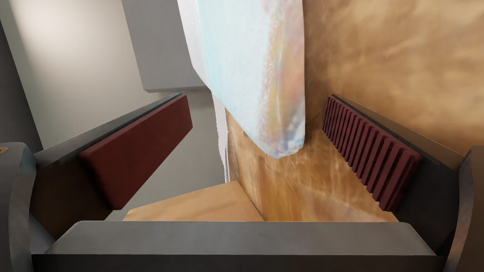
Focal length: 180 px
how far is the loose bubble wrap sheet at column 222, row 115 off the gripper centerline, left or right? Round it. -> My estimate is 0.11 metres left.
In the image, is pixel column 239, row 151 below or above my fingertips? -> In the image, pixel column 239, row 151 is below the fingertips.
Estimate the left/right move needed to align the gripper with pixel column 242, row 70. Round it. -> Just about 0.01 metres left.
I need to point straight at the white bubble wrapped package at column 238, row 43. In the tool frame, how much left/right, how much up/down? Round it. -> The gripper should go 0.01 metres left and 0.04 metres up.
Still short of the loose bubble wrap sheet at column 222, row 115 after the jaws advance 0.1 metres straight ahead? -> Yes.
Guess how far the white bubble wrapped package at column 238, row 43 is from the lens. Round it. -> 0.12 metres.
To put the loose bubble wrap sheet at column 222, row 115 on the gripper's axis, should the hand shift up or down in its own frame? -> To aim directly at the loose bubble wrap sheet at column 222, row 115, the end effector must shift, in its own frame, down.
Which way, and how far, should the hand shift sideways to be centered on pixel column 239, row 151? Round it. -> Around 0.05 metres left.
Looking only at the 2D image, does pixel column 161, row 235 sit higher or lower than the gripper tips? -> In the 2D image, pixel column 161, row 235 appears lower than the gripper tips.
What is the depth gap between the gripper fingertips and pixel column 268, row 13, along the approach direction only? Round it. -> Pixel column 268, row 13 is 0.01 metres ahead.
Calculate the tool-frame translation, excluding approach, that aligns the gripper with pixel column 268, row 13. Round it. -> Aligning the claw with pixel column 268, row 13 in the gripper frame takes 0.01 metres right and 0.05 metres up.
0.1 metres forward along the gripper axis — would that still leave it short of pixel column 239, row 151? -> Yes.
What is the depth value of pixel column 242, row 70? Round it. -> Its depth is about 0.13 metres.
